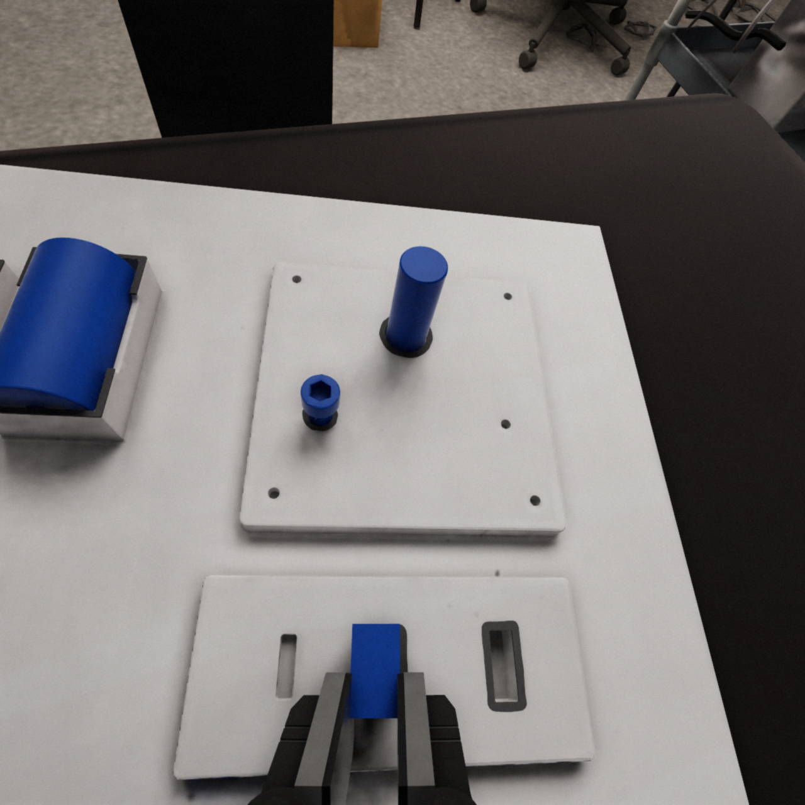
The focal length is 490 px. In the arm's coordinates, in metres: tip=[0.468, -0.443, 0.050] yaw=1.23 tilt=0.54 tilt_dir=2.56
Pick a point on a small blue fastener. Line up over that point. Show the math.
Small blue fastener: pixel (324, 404)
Spot straight below the gripper: (367, 716)
Error right in the picture ≈ -0.018 m
Error up in the picture ≈ 0.087 m
Picture right, in the arm's axes = (cos(yaw), sin(yaw)) = (cos(1.23), sin(1.23)) = (0.334, 0.942)
Picture up, in the arm's axes = (-sin(yaw), cos(yaw)) = (-0.942, 0.334)
Move = error right × picture right + error up × picture up = -0.018 × (0.334, 0.942) + 0.087 × (-0.942, 0.334) = (-0.088, 0.012) m
New position = tip + move = (0.468, -0.443) + (-0.088, 0.012) = (0.380, -0.431) m
Distance to move = √((-0.088)² + 0.012²) = 0.089 m
Already lined up (within 0.02 m)? 0.089 ≥ 0.02, so no
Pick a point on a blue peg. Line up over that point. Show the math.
Blue peg: pixel (421, 300)
Spot straight below the gripper: (367, 716)
Error right in the picture ≈ 0.012 m
Error up in the picture ≈ 0.121 m
Picture right, in the arm's axes = (cos(yaw), sin(yaw)) = (cos(1.23), sin(1.23)) = (0.334, 0.942)
Picture up, in the arm's axes = (-sin(yaw), cos(yaw)) = (-0.942, 0.334)
Move = error right × picture right + error up × picture up = 0.012 × (0.334, 0.942) + 0.121 × (-0.942, 0.334) = (-0.110, 0.052) m
New position = tip + move = (0.468, -0.443) + (-0.110, 0.052) = (0.358, -0.391) m
Distance to move = √((-0.110)² + 0.052²) = 0.122 m
Already lined up (within 0.02 m)? 0.122 ≥ 0.02, so no
